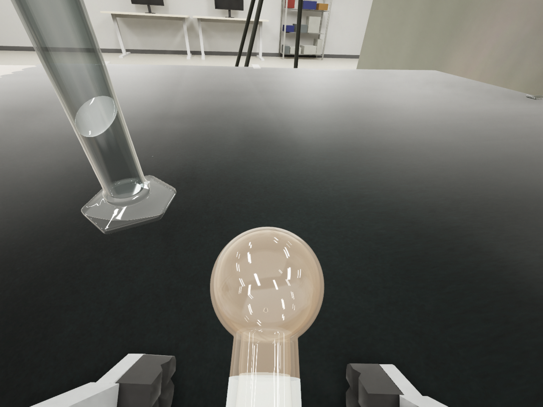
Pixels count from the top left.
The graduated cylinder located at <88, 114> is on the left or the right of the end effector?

left

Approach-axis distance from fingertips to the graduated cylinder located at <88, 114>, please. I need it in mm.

35 mm

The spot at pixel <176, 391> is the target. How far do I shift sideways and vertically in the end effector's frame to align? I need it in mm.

33 mm to the left, then 12 mm down

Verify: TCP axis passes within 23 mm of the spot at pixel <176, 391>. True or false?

false

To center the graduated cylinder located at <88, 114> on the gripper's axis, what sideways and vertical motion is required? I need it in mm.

93 mm to the left, then 111 mm up

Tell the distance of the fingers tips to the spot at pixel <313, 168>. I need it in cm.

18.5 cm

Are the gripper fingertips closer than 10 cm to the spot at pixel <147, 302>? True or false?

true

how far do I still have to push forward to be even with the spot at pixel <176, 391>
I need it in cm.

1.3 cm

